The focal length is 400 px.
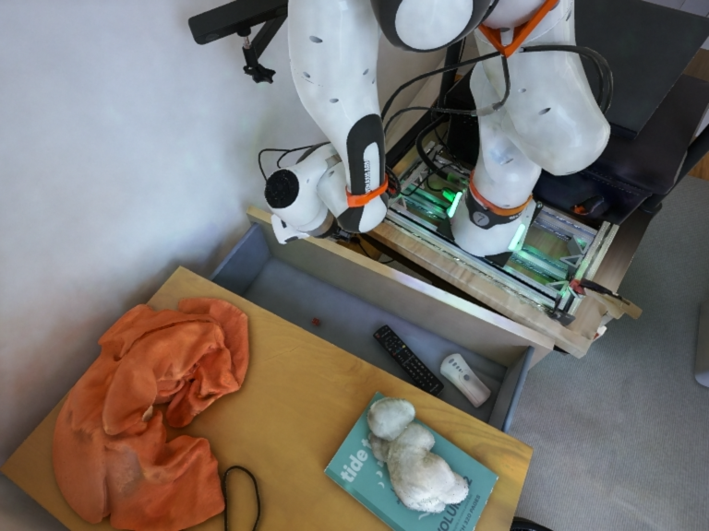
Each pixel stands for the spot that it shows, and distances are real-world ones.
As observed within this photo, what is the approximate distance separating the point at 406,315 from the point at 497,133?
0.529 metres

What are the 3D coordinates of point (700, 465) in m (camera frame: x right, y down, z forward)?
(1.151, 0.665, 1.332)

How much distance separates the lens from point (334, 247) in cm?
98.0

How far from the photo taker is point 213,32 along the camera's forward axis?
634 mm

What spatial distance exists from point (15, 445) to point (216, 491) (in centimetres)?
46.6

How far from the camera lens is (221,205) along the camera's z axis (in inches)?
41.46

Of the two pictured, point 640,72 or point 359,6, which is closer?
point 359,6

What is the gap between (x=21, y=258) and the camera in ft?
2.152

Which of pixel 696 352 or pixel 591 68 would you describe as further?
pixel 696 352

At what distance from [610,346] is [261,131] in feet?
4.899

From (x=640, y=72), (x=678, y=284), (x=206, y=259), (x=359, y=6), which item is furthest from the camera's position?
(x=678, y=284)

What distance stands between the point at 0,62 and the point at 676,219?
2.365 m

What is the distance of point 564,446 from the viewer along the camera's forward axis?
137.5cm

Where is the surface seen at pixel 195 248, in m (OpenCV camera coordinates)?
(-0.410, -0.044, 1.031)

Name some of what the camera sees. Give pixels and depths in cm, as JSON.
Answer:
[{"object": "white plush toy", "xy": [421, 480], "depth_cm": 57.7}, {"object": "orange cloth", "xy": [90, 451], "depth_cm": 59.7}, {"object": "white small remote control", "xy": [465, 375], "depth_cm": 95.2}]

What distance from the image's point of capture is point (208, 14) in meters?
0.626

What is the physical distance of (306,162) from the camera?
69.4cm

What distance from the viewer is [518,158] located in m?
0.694
